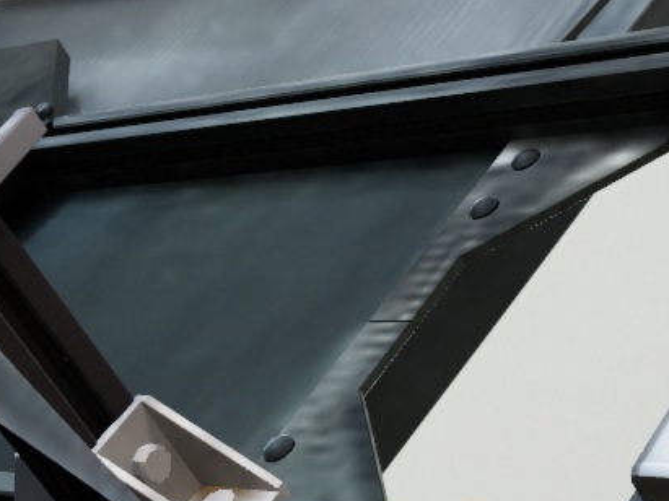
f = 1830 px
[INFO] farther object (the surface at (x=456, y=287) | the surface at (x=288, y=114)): the surface at (x=288, y=114)
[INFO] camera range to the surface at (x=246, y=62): 25.7 inches
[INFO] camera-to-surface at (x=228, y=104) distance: 22.7 inches
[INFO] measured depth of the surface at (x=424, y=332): 18.1 inches
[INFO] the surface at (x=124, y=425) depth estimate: 14.9 inches
